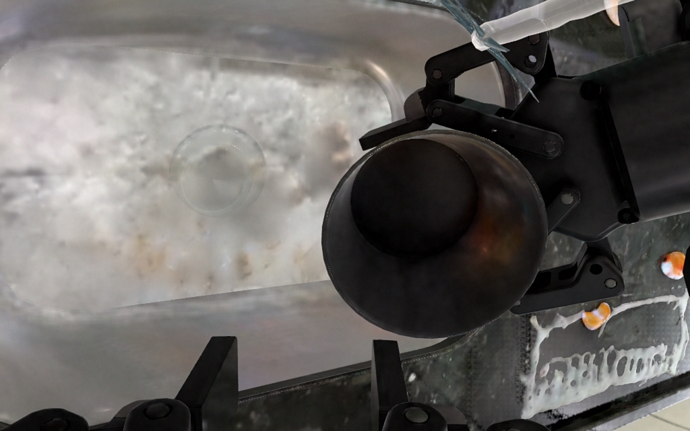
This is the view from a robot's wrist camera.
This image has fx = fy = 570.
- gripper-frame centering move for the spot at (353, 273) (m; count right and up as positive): (0.01, -0.01)
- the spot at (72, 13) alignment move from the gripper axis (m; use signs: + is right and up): (-0.20, 0.14)
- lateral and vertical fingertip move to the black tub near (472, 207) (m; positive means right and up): (0.08, 0.01)
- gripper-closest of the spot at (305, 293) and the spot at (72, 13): spot at (72, 13)
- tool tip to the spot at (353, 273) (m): 0.13
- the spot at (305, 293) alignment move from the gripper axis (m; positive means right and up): (-0.04, -0.13)
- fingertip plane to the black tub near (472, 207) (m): 0.17
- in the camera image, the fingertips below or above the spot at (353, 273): below
